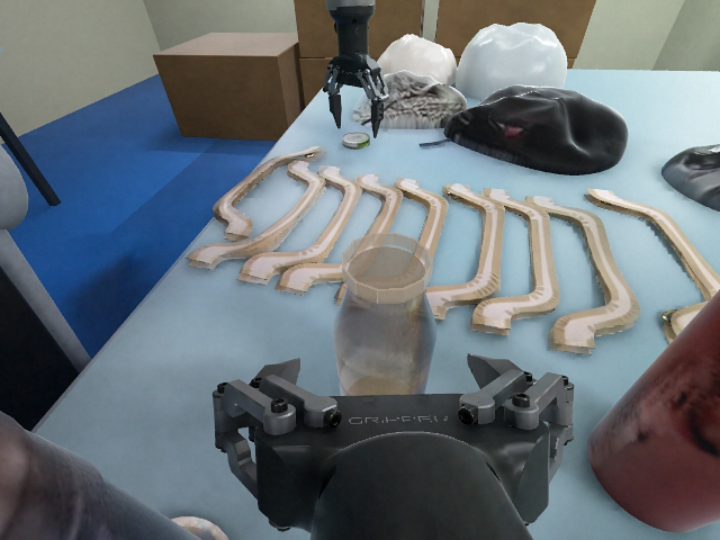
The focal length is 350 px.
Range to the translucent bottle near (x=386, y=348)? Answer in cm. Leave out the unit.

18.8

Along the viewing direction, how far away is the spot at (x=663, y=200)? Answer in cm. Leave out the unit.

50.9

quick q: the bent tan strip near (x=491, y=286) under 20 cm from the cam?

no

